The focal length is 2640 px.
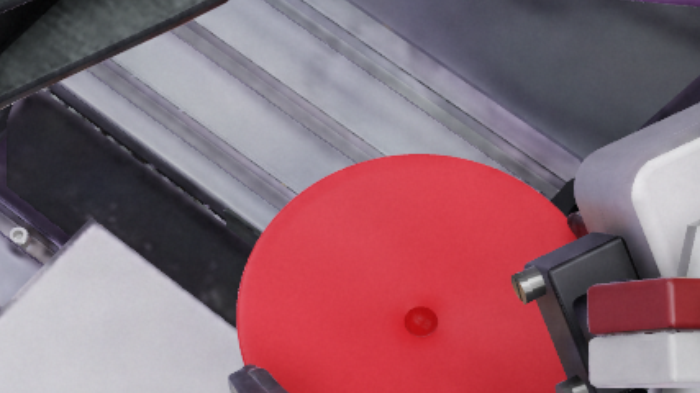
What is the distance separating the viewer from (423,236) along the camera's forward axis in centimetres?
55.1

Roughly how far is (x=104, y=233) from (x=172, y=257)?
0.03 metres

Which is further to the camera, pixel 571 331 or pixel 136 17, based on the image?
pixel 136 17

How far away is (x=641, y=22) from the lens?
911mm

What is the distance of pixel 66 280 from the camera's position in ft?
2.86

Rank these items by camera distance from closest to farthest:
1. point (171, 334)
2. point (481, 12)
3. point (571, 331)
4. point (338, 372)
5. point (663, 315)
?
point (663, 315)
point (571, 331)
point (338, 372)
point (171, 334)
point (481, 12)

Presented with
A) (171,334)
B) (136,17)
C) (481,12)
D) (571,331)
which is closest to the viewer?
(571,331)

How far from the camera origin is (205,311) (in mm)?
864

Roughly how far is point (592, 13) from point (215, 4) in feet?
1.67

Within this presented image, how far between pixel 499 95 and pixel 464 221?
350 millimetres

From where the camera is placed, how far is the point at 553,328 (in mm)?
388

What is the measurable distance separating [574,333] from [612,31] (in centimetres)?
53.7

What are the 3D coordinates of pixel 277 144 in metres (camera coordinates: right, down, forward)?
(-0.024, -0.018, 0.897)

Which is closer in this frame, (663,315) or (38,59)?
(663,315)

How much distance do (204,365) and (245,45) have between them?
0.409 ft

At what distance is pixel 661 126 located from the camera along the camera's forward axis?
1.298 feet

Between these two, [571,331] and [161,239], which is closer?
[571,331]

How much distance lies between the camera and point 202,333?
2.822 ft

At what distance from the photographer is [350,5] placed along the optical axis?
3.027ft

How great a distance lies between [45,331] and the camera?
2.830ft

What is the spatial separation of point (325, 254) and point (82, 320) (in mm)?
328

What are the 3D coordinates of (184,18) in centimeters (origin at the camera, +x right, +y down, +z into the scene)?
(-2.6, -2.8, 41.8)

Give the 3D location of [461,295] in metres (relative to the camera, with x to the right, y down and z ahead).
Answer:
(0.023, 0.020, 0.546)
